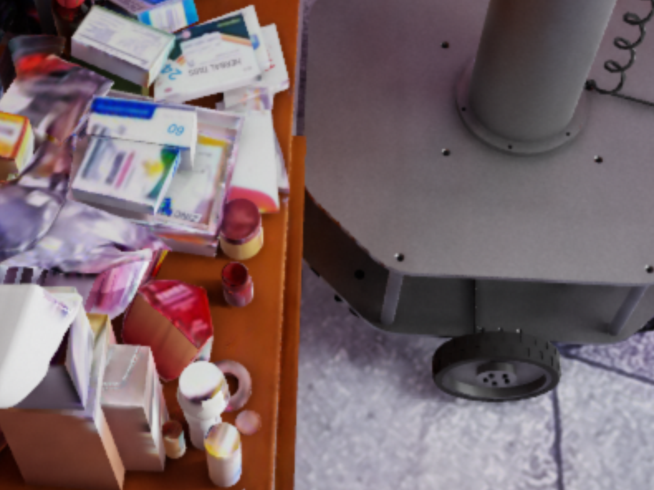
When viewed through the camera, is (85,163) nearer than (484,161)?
Yes

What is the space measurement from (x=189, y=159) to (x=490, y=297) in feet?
2.915

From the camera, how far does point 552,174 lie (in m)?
1.897

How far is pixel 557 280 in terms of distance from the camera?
1.824 m

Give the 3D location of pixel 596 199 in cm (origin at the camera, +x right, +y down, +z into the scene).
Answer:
(38.1, -6.4, 188.2)

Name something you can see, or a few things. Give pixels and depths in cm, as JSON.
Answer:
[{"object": "whitish-grey box", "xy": [136, 427], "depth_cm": 106.7}]

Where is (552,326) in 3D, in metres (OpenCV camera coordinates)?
(0.342, 0.124, 2.018)

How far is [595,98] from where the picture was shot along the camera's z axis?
6.429 ft

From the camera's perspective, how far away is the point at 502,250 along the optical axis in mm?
1838

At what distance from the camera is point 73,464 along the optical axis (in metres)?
1.101

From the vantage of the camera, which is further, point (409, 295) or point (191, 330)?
point (409, 295)

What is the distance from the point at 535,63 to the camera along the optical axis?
5.693 feet

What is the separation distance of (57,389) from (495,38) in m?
0.972

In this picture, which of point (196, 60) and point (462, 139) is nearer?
point (196, 60)

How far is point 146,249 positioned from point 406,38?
3.084 ft

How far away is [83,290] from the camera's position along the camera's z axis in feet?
3.757

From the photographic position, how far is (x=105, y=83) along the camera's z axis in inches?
49.71

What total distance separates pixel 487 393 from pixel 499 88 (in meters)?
0.528
